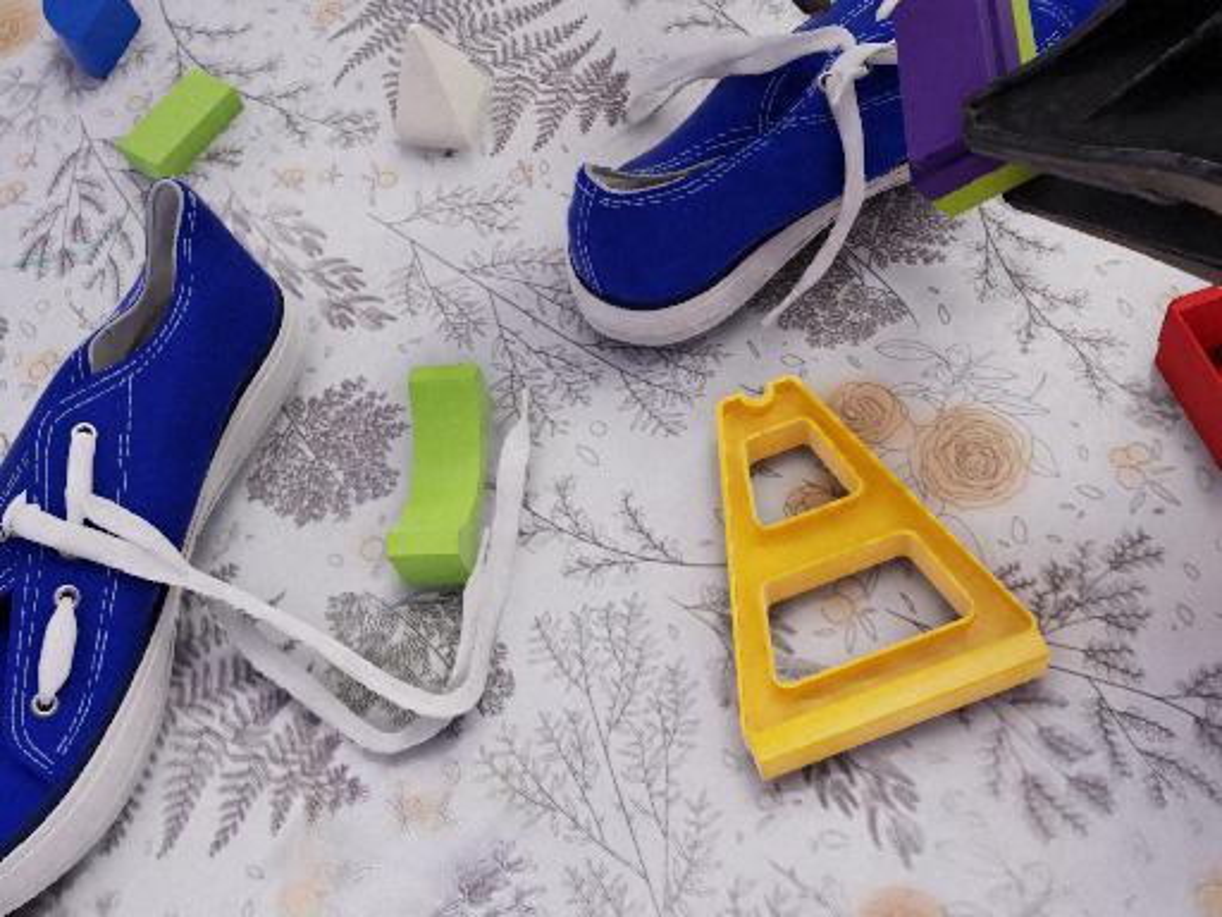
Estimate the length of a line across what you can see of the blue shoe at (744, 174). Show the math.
Physical size ≈ 10.7 cm
Edge pixels: (701, 48), (789, 305)
Size in pixels = √((789 − 701)² + (305 − 48)²) = 272 px
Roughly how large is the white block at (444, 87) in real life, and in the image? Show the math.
Physical size ≈ 4.2 cm
Edge pixels: (437, 147), (450, 45)
Size in pixels = √((450 − 437)² + (147 − 45)²) = 103 px
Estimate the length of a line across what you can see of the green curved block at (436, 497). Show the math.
Physical size ≈ 7.9 cm
Edge pixels: (428, 584), (450, 365)
Size in pixels = √((450 − 428)² + (584 − 365)²) = 220 px
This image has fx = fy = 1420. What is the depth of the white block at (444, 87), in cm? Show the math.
Distance from the camera = focal length × physical size ÷ size in pixels = 1420 × 4.2 ÷ 103 = 57.9 cm
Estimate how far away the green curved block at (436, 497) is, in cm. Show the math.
Distance from the camera = focal length × physical size ÷ size in pixels = 1420 × 7.9 ÷ 220 = 51.0 cm
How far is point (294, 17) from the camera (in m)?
0.65
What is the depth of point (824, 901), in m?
0.42
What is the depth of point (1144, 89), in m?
0.33
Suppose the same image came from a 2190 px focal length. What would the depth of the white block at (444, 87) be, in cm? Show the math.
Distance from the camera = focal length × physical size ÷ size in pixels = 2190 × 4.2 ÷ 103 = 89.3 cm
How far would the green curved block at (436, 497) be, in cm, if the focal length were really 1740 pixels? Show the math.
Distance from the camera = focal length × physical size ÷ size in pixels = 1740 × 7.9 ÷ 220 = 62.5 cm
